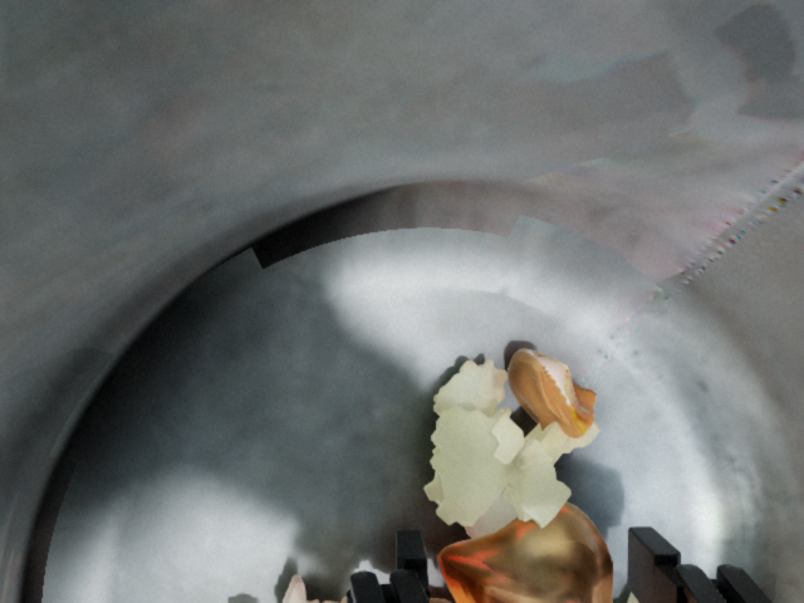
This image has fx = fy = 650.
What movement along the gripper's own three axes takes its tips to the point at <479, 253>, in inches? Roughly 0.5 in to the left, 3.5 in up and 0.6 in forward.
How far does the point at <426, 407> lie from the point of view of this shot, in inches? That's 7.8 in.
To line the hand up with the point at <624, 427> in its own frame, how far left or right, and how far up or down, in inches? Aligning the claw with the point at <624, 427> in the tool frame takes 1.5 in to the right and 1.3 in up.
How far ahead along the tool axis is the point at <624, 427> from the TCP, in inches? Estimated 1.0 in.
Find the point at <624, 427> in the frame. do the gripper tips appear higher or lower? The gripper tips are lower in the frame.
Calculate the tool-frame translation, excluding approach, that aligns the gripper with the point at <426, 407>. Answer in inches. Aligning the claw with the point at <426, 407> in the end effector's frame takes 1.1 in to the left and 1.7 in up.
